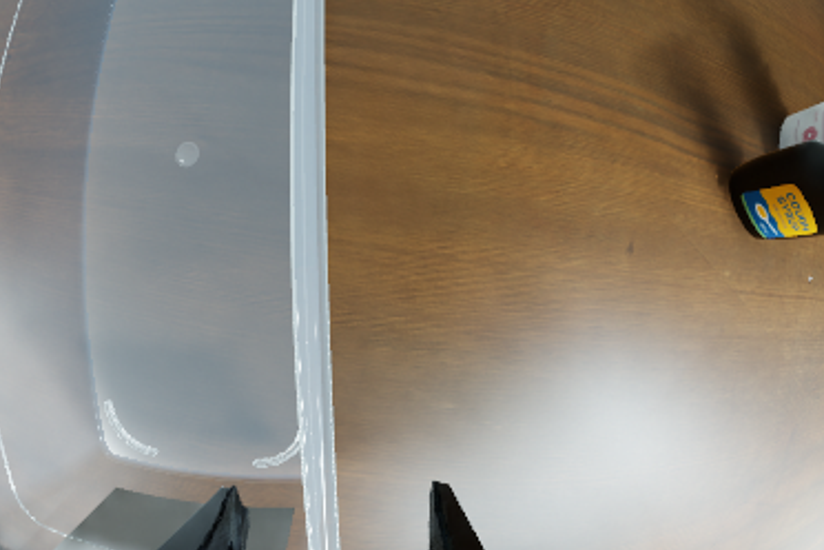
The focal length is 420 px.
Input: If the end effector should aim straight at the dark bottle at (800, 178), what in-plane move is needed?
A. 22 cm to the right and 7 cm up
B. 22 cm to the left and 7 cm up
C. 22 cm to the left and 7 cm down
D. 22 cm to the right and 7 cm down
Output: A.
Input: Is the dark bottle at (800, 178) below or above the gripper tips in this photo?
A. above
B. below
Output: A.
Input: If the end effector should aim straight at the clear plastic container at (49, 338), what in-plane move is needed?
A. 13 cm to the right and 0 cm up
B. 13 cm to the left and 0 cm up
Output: B.
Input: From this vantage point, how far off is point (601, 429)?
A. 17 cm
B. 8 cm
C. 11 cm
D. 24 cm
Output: A.
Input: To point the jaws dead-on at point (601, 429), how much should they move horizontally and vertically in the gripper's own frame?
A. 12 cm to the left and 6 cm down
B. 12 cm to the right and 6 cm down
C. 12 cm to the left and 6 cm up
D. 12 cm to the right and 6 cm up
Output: B.
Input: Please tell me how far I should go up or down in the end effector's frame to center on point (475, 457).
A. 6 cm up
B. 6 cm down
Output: B.
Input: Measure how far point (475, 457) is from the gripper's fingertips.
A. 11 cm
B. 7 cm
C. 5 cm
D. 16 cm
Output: A.
